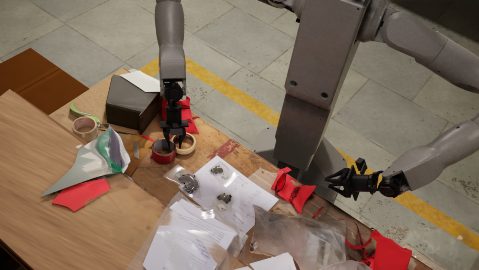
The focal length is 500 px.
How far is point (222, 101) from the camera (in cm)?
328.5
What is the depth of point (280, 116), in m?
2.04
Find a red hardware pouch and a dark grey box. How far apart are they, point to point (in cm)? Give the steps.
Red hardware pouch: pixel (280, 182), depth: about 186.8 cm
Dark grey box: pixel (124, 101), depth: about 193.1 cm
Difference in the image plane: about 66.5 cm
Depth difference = 193.1 - 186.8 = 6.3 cm
Straight-line distance = sqrt(difference in the image plane^2 + depth difference^2) = sqrt(66.5^2 + 6.3^2) = 66.8 cm
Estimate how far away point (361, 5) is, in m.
1.52
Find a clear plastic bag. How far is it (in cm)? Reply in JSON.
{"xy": [210, 249], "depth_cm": 149.0}
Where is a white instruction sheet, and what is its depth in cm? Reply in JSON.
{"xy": [207, 189], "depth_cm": 183.1}
